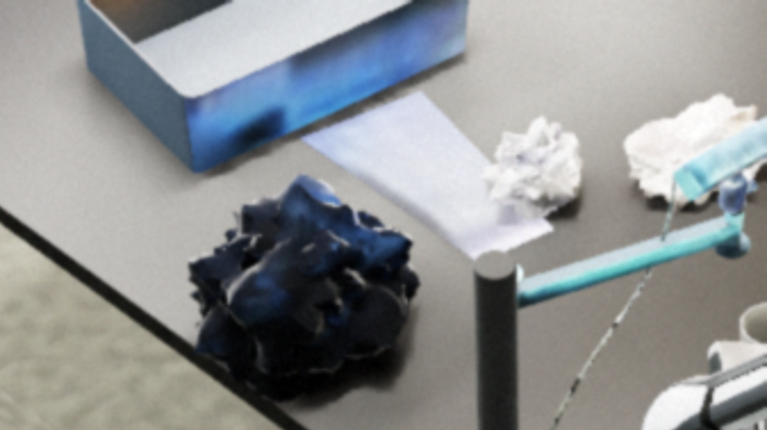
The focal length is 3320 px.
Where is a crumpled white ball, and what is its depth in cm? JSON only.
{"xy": [540, 164], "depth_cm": 395.4}
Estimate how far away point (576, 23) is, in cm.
425.3
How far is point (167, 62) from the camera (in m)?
4.225
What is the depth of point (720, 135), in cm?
398.0
